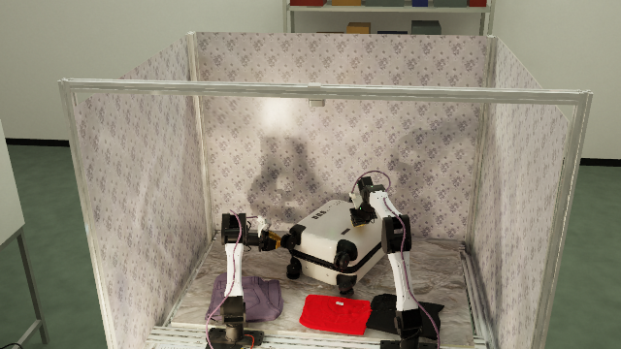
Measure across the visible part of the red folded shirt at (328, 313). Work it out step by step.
Actual size ≈ 24.8 cm
Opposite edges: (302, 310), (368, 318)
Size in the image = √((368 - 302)² + (318 - 310)²) = 66 px
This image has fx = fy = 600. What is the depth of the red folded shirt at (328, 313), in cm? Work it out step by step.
Distance = focal length · actual size / size in the image = 600 · 24.8 / 66 = 225.5 cm
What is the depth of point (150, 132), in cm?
210.5
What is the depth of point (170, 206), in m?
2.324
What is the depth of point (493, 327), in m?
2.225
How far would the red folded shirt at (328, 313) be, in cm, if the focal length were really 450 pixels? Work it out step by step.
Distance = focal length · actual size / size in the image = 450 · 24.8 / 66 = 169.1 cm
